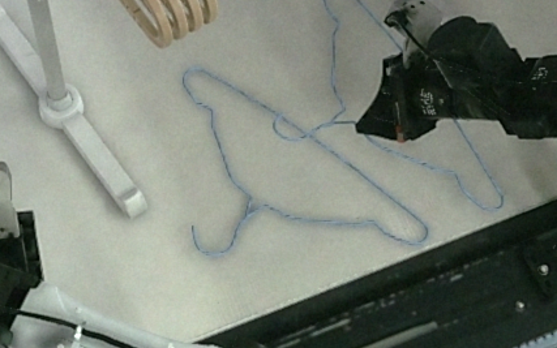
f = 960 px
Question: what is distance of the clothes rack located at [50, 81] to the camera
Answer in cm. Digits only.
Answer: 122

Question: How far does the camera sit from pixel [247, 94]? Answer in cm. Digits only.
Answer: 132

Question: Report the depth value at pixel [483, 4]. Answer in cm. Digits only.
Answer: 141

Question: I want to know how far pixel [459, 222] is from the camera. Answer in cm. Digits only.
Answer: 127

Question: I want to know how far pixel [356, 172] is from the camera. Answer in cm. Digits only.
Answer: 129

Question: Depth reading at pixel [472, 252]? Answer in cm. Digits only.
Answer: 127

